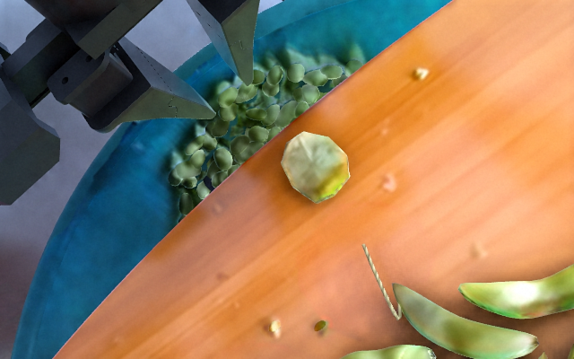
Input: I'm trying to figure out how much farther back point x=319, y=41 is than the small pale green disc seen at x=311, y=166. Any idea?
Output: 4.9 inches
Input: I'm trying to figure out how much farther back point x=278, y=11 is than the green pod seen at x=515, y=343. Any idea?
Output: 6.6 inches
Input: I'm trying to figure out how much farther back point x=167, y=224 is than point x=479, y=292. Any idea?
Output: 8.1 inches
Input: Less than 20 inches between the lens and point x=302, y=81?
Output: Yep
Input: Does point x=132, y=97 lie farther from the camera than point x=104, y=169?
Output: Nope
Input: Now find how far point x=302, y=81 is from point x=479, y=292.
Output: 8.5 inches
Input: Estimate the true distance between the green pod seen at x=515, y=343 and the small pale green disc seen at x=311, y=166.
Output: 3.7 inches
